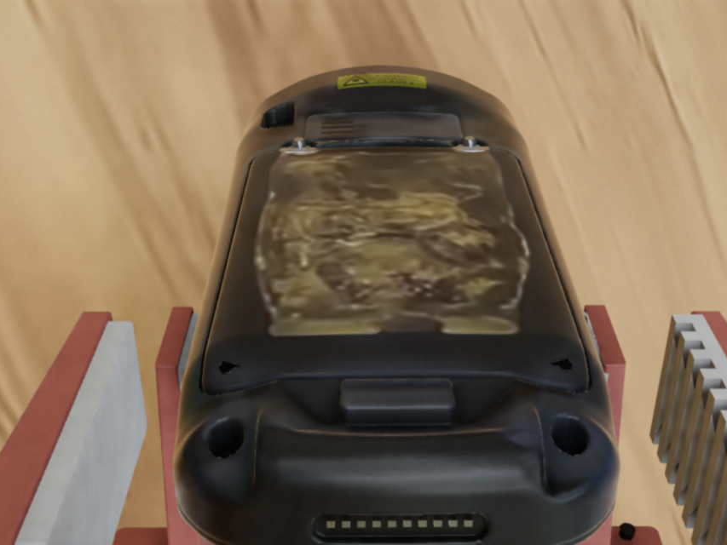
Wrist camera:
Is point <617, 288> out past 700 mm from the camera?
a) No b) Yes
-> a) No
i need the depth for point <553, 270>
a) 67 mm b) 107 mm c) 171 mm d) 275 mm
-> c) 171 mm
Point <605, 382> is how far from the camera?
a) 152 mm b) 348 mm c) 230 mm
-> a) 152 mm
